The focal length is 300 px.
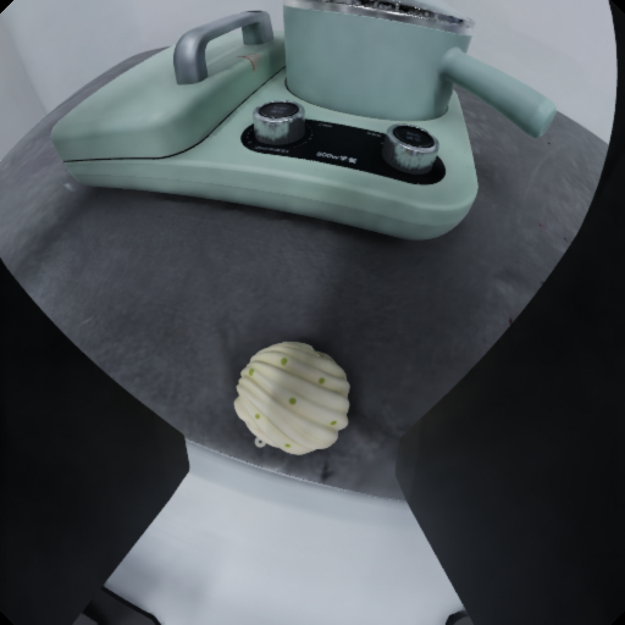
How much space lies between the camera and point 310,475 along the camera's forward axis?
139mm

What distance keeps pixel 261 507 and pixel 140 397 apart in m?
0.09

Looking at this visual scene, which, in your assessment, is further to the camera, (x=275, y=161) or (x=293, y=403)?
(x=275, y=161)

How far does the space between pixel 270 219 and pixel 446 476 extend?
202 millimetres

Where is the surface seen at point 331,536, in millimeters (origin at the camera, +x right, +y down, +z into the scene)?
(10, 117, 125)

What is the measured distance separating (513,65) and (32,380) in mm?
830

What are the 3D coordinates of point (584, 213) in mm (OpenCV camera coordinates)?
(338, -124, 246)

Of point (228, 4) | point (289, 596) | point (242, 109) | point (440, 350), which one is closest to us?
point (289, 596)

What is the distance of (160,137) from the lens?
14.8 centimetres

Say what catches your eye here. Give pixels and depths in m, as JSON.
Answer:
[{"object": "green pot", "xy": [349, 76], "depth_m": 0.160}, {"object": "cream twisted bun", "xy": [305, 385], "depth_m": 0.124}]

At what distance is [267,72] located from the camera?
0.21 meters

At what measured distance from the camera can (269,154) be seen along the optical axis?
0.16 metres

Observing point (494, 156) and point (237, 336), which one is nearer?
point (237, 336)

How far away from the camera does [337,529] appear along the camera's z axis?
0.13 meters

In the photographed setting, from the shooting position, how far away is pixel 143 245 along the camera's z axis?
0.20 m

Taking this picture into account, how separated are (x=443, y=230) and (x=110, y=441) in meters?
0.18

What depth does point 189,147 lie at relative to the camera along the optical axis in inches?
6.45

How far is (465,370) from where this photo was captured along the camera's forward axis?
165mm
